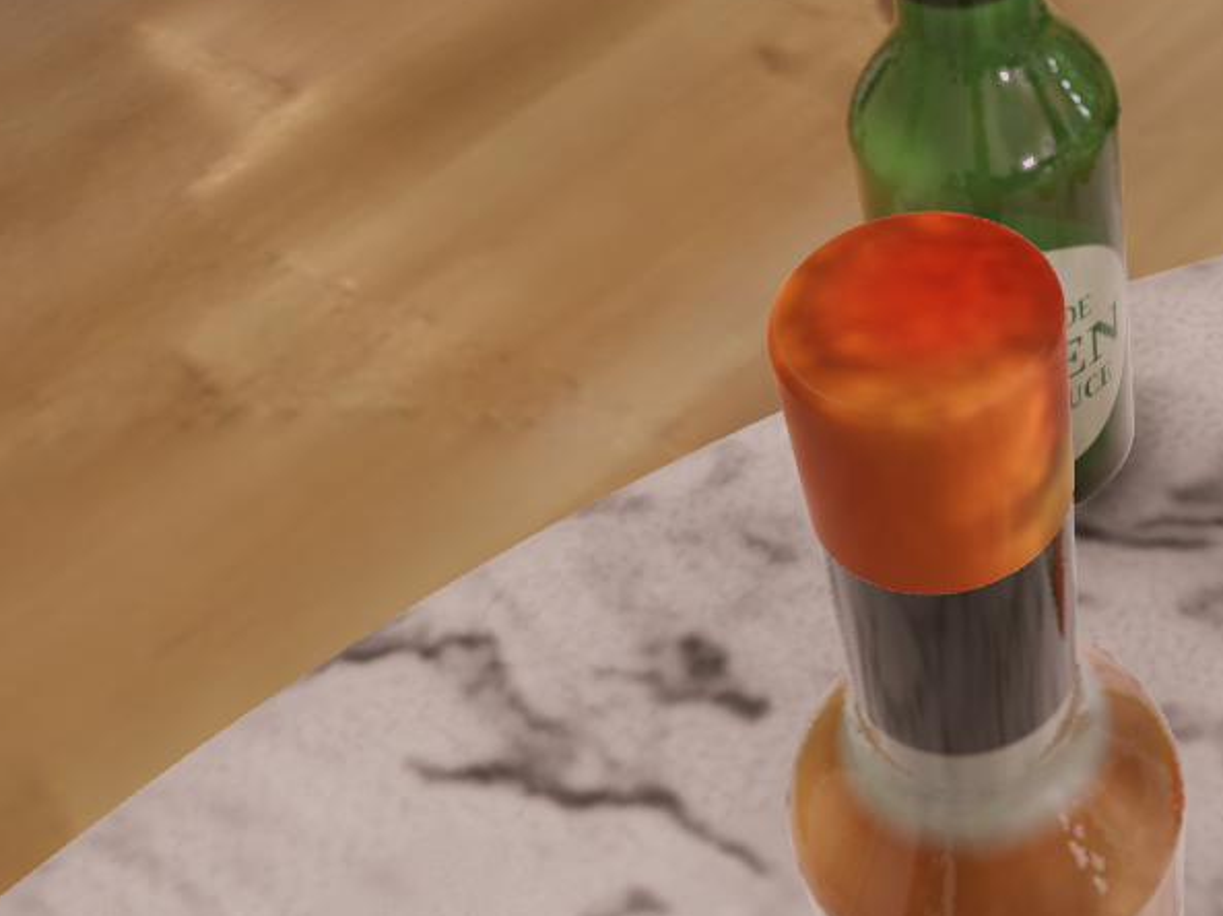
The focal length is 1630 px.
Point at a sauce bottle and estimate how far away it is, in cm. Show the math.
Position in the image: (1063, 776)
Edge pixels: (802, 881), (1183, 835)
Apparent span = sqrt((1183 - 802)**2 + (881 - 835)**2) = 384 px
True span ~ 4.5 cm
Distance from the camera = focal length * true span / apparent span = 1630 * 4.5 / 384 = 19.1 cm
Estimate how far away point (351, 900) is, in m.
0.31
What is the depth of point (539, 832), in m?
0.31
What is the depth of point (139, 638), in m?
1.32
